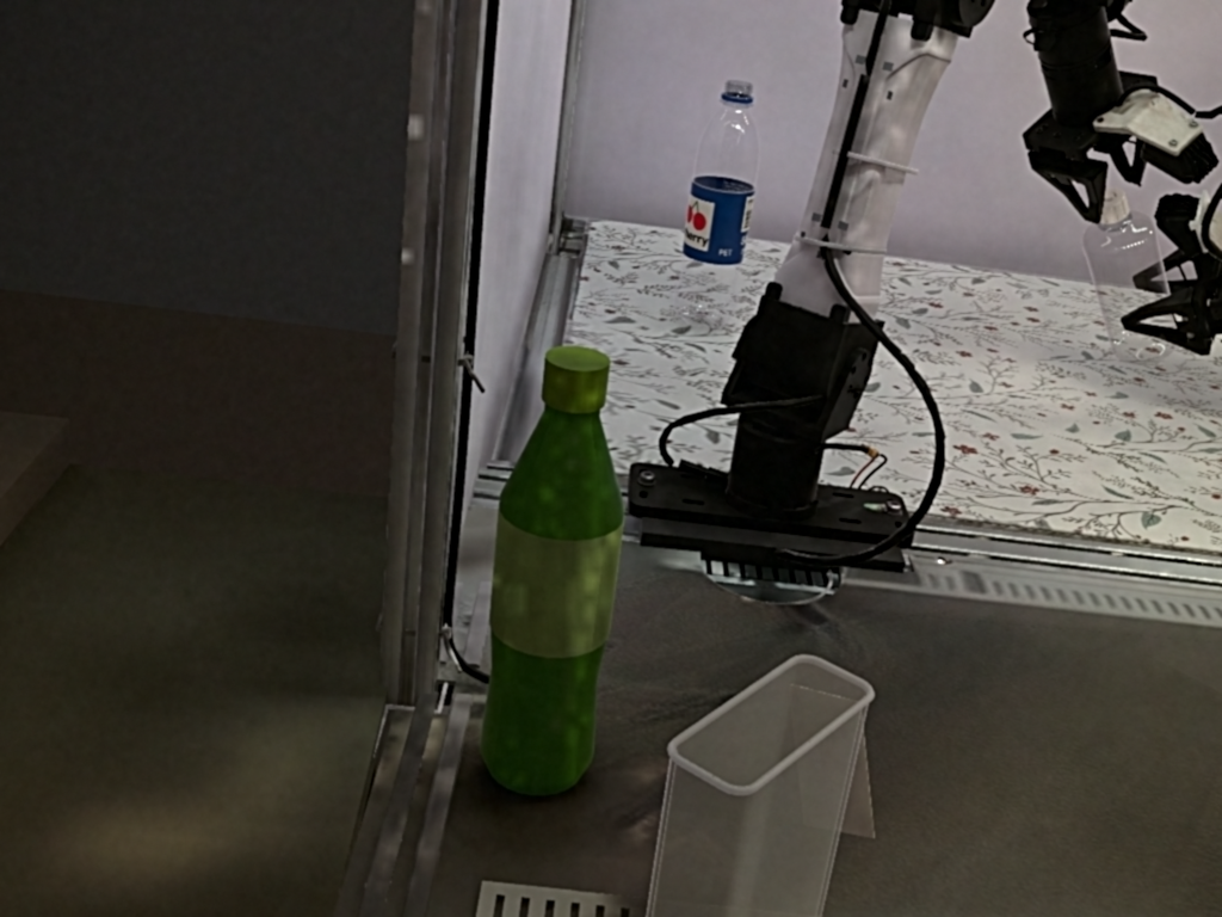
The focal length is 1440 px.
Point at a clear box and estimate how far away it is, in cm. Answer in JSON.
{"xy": [790, 730], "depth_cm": 53.5}
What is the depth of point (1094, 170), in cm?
119.1
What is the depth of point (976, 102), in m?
1.678
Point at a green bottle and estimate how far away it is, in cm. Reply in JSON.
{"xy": [576, 512], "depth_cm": 65.8}
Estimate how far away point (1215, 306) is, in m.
1.249
